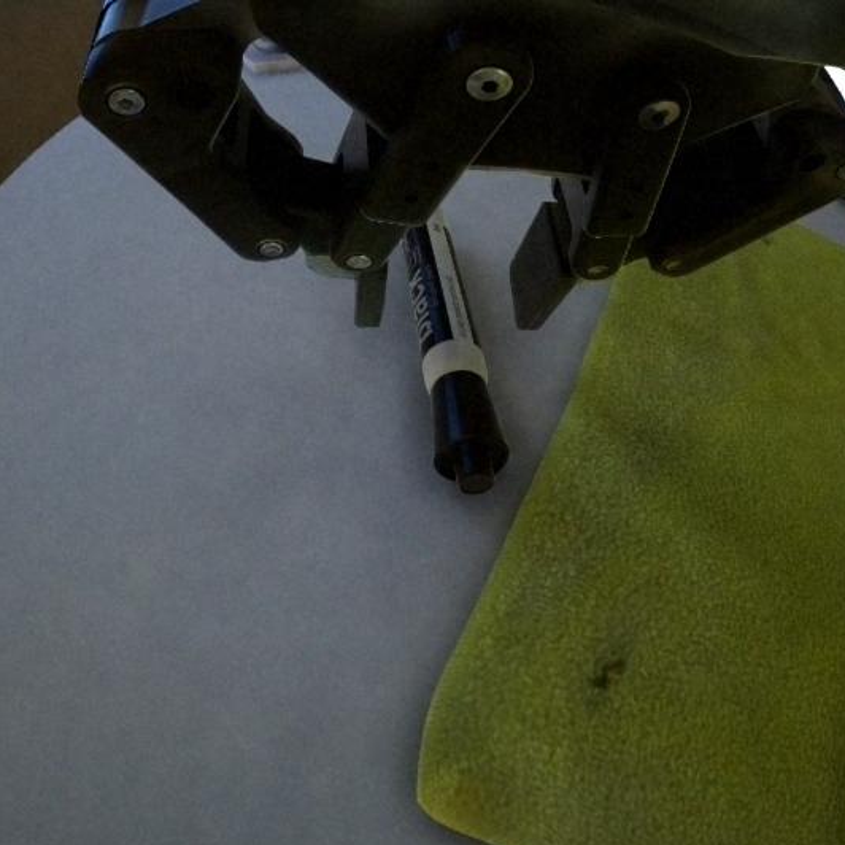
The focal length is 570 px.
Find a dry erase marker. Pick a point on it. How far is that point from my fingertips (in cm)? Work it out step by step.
Where the fingertips would meet: pixel (446, 301), depth ≈ 16.1 cm
Dry erase marker: pixel (424, 262), depth ≈ 17.1 cm
Forward = object depth − fingertip depth = 17.1 − 16.1 = 1.0 cm
Right of the fingertips ≈ -0.5 cm
Down from the fingertips ≈ -1.5 cm
Total distance = √(forward² + right² + down²) = √(1.0² + (-0.5)² + (-1.5)²) = 1.9 cm
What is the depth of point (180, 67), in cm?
5.9
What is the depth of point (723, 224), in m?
0.093
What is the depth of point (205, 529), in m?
0.131
